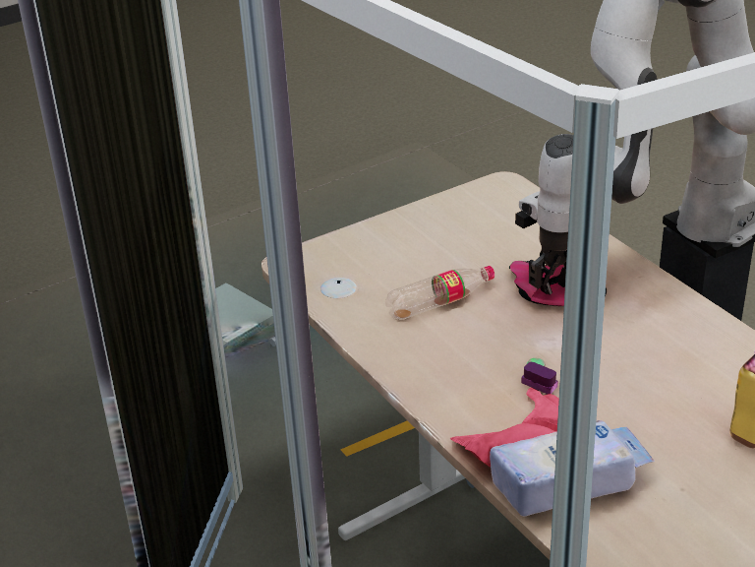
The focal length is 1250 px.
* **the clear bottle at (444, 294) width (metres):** 0.06
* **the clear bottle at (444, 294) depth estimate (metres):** 2.56
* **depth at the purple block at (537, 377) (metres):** 2.35
